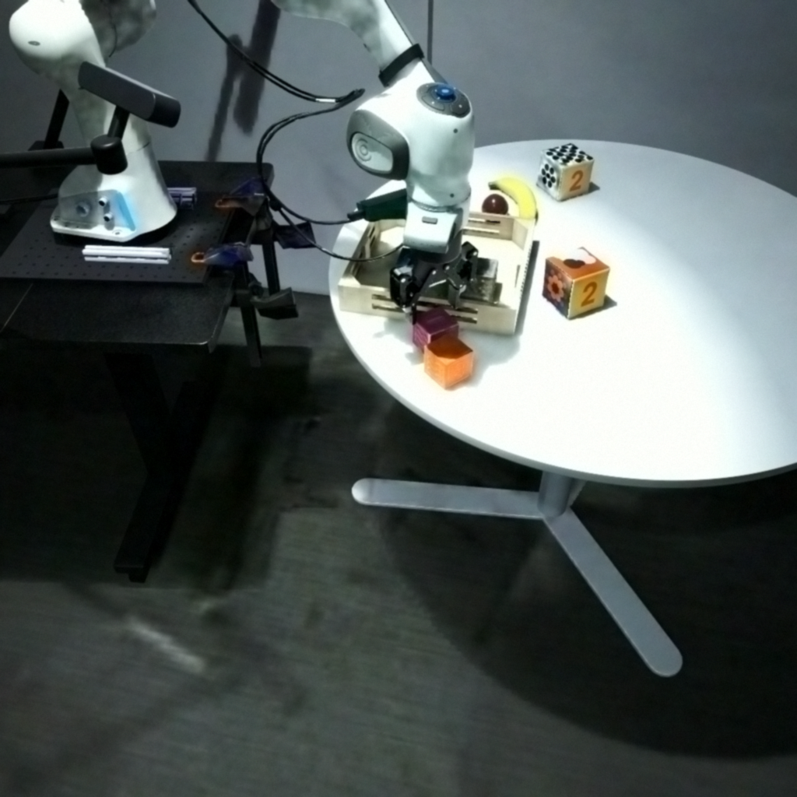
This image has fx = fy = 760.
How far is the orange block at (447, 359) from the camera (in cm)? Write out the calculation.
Real size ≈ 7.5 cm
Endpoints: (437, 338), (459, 382)
Size in the image = √((459 - 437)² + (382 - 338)²) = 49 px
Depth = focal length × real size / size in the image = 760 × 7.5 / 49 = 116.3 cm
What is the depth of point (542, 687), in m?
1.565
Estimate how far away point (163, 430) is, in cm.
177.5
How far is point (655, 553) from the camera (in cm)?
179.3
